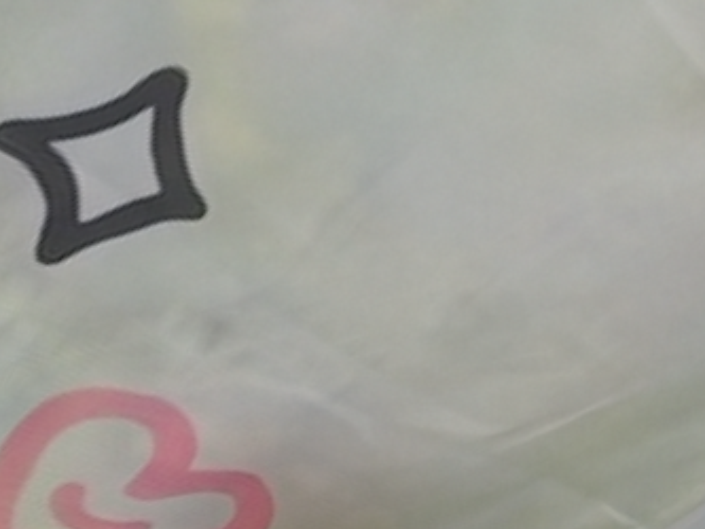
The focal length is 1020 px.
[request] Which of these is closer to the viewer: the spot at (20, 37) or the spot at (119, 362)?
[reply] the spot at (20, 37)
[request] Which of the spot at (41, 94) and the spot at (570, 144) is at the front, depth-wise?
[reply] the spot at (41, 94)
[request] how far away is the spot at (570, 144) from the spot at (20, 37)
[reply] 0.179 meters
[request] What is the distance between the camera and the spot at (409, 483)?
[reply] 0.430 meters
